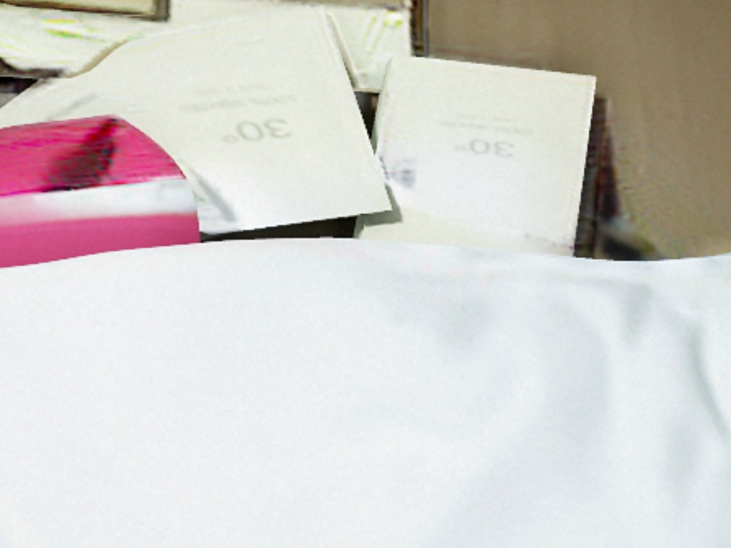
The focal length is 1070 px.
How far does the camera sit from the spot at 348,137? Tell me briefly.
Around 260 mm.
Is the camera more than 300 mm away from the spot at 292,338? (yes/no)
No
From where this photo was taken, how far away is the spot at 584,304? Tell me briefly.
It's about 192 mm away.
What's the camera's distance to the spot at 62,380? Tell me briefly.
The spot at 62,380 sits about 190 mm away.
depth of the spot at 682,366
Tell me briefly.
Maybe 189 mm.
Say the depth of the spot at 49,307. Tell me briefly.
About 195 mm from the camera.
